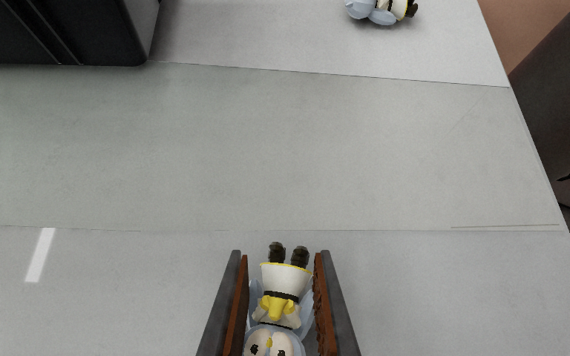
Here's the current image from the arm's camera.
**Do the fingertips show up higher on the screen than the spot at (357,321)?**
yes

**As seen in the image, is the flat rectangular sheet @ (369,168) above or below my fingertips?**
above

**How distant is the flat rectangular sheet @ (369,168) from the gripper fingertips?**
approximately 4.2 inches

